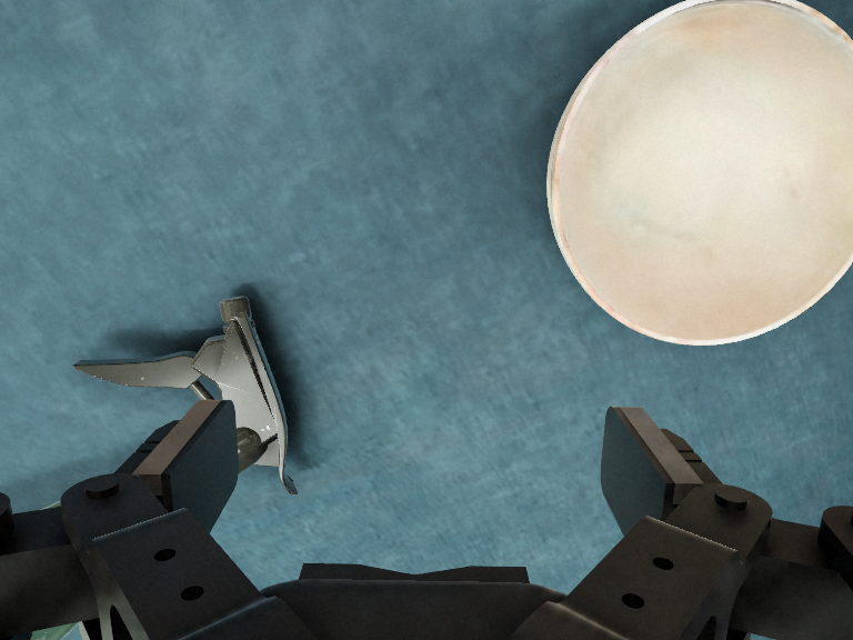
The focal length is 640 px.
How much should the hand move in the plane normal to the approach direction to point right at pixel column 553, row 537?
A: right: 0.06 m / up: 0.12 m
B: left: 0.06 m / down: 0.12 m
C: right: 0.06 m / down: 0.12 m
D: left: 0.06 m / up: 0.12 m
C
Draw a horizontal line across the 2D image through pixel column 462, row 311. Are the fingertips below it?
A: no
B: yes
B
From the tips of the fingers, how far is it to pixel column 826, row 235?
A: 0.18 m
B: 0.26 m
A
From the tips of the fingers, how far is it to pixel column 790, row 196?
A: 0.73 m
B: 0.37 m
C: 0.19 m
C
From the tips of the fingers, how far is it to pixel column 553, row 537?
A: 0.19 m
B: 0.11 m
A
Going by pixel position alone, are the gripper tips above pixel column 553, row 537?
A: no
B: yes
B
